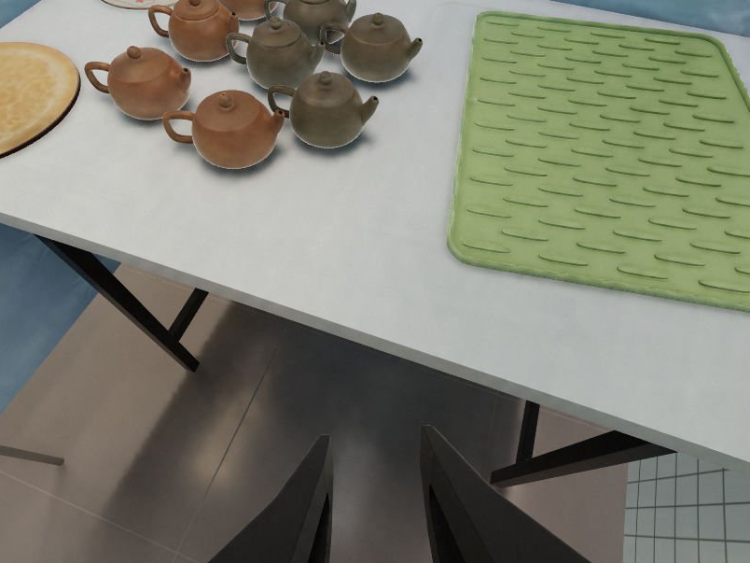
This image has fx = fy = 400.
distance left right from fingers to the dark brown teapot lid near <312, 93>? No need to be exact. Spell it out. Five centimetres left
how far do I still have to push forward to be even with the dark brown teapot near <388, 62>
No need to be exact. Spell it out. Forty-two centimetres
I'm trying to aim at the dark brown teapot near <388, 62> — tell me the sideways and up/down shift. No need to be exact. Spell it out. Three centimetres right; fourteen centimetres up
